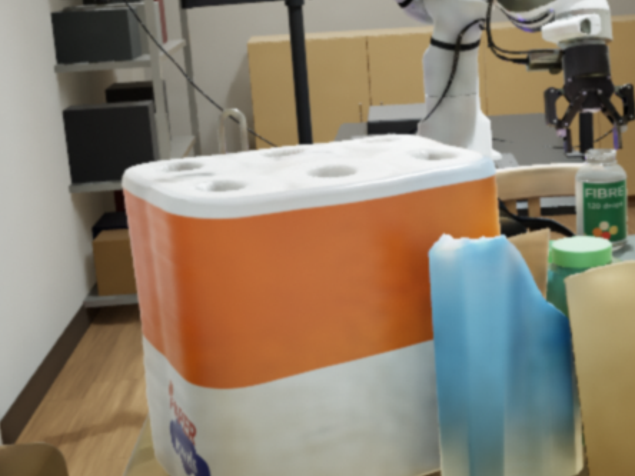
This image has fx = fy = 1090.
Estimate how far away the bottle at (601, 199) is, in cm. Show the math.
Actual size ≈ 7.8 cm
Opposite edges: (576, 200), (626, 199)
Size in the image = √((626 − 576)² + (200 − 199)²) = 50 px
Distance from the camera = focal length × actual size / size in the image = 1090 × 7.8 / 50 = 170.0 cm
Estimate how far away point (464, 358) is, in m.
0.941
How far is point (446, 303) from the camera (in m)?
0.939
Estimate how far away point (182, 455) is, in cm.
99.3
